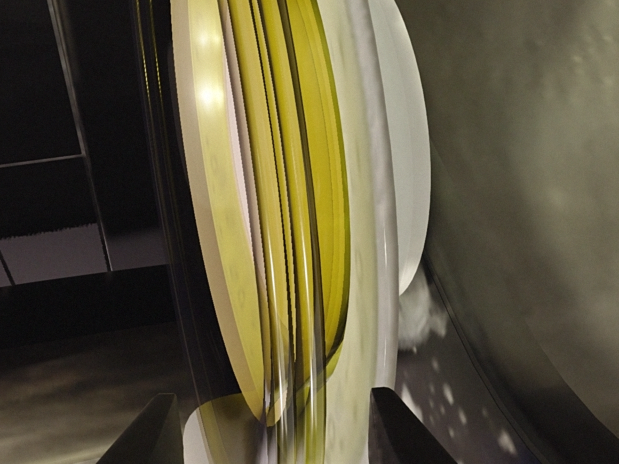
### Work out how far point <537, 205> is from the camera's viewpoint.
0.196m

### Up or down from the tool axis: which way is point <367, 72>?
up

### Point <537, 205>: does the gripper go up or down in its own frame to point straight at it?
down

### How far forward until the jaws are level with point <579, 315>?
0.063m

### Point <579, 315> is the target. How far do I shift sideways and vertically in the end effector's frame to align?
0.078m right, 0.028m down

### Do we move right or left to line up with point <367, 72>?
right

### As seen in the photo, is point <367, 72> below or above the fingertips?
above

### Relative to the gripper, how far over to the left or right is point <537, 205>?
0.076m right

